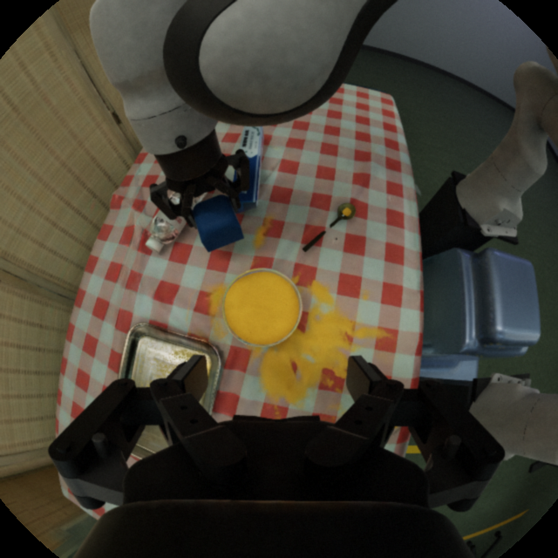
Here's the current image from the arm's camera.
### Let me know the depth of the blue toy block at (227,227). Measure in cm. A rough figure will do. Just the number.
33

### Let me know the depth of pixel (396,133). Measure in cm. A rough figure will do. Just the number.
53

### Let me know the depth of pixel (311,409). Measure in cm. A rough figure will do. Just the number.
34

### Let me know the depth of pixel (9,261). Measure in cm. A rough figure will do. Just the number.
32

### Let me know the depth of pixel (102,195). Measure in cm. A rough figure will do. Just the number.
53

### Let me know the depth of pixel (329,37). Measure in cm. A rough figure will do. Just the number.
7

